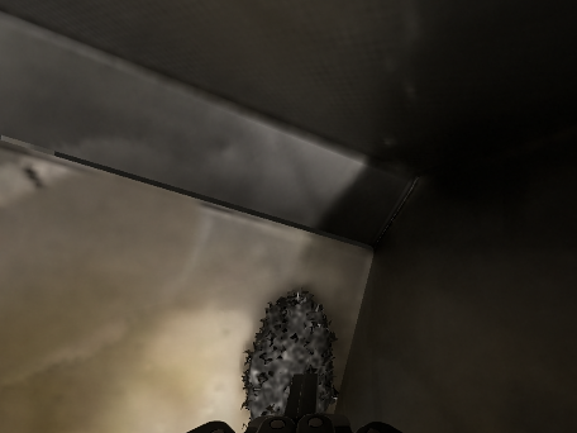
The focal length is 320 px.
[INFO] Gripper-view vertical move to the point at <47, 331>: up
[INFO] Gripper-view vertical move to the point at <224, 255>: up
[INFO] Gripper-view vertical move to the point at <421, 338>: up
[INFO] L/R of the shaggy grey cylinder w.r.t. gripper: left
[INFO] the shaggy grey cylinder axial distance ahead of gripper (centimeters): 3.8
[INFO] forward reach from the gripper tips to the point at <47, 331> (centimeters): 1.3
